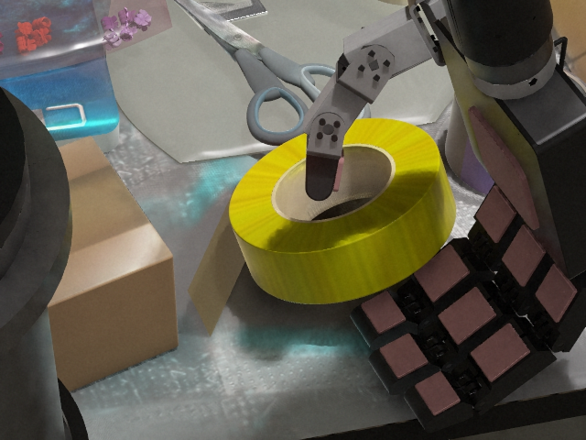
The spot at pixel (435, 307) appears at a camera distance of 1.173 m.
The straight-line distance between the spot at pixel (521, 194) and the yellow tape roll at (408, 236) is 0.125 m.
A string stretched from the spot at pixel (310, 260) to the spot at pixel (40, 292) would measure 0.468 m.
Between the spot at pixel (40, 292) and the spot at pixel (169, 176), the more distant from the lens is the spot at pixel (169, 176).
